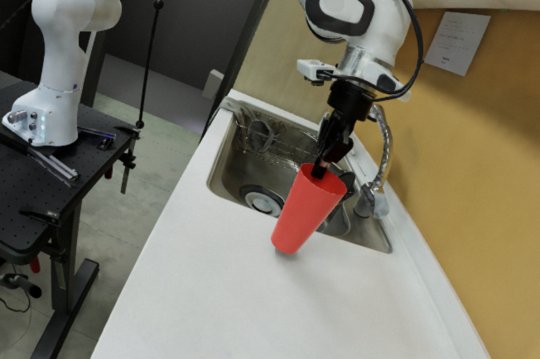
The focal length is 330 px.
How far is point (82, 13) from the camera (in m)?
0.598
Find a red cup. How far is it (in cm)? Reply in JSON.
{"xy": [314, 205], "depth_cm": 51.3}
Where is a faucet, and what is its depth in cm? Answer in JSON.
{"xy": [368, 198], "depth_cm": 86.2}
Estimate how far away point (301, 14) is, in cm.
144.0
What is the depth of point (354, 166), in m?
1.258
